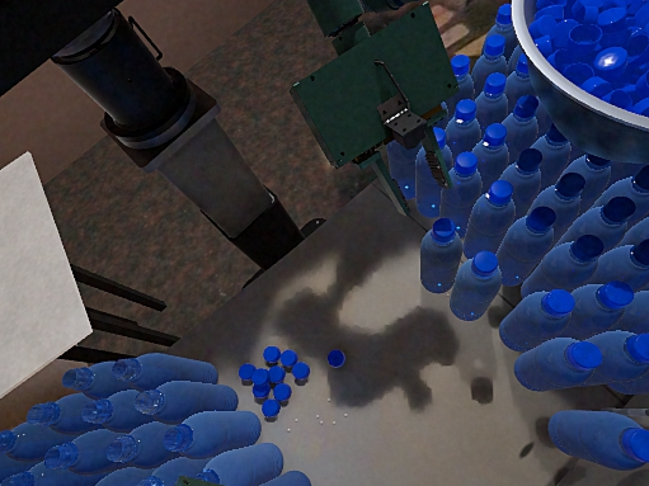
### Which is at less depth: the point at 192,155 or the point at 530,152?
The point at 530,152, I think.

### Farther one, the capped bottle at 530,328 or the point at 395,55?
The capped bottle at 530,328.

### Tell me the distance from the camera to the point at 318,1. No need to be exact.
Roughly 13 in from the viewpoint.

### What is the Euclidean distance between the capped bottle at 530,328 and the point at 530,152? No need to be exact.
About 9 in, straight-line.

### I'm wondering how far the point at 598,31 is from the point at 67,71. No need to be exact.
approx 23 in

